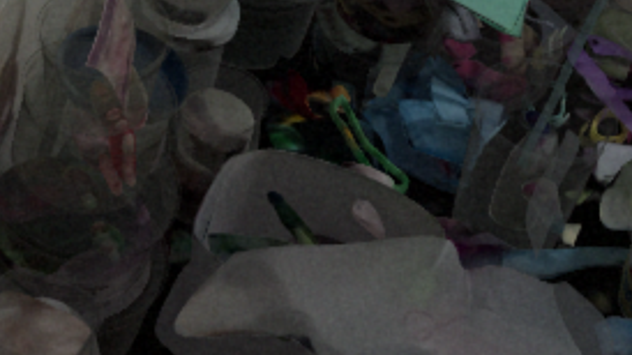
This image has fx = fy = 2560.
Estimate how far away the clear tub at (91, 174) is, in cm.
190.7
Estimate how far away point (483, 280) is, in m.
2.071
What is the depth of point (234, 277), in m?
1.939
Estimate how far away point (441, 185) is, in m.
2.202
